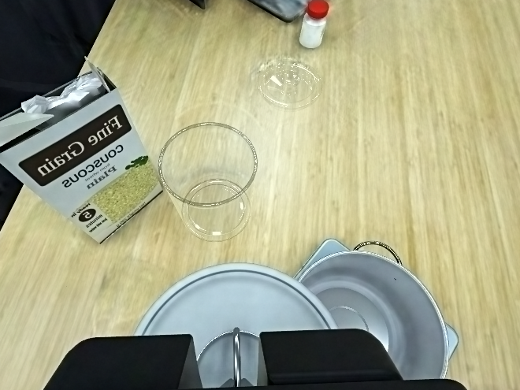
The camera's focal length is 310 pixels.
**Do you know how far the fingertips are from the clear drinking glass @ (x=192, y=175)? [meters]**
Something like 0.244 m.

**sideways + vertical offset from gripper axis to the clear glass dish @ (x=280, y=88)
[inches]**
You'd move 2.5 in right and 5.5 in up.

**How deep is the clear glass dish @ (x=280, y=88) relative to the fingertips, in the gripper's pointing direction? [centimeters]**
Approximately 35.2 cm.

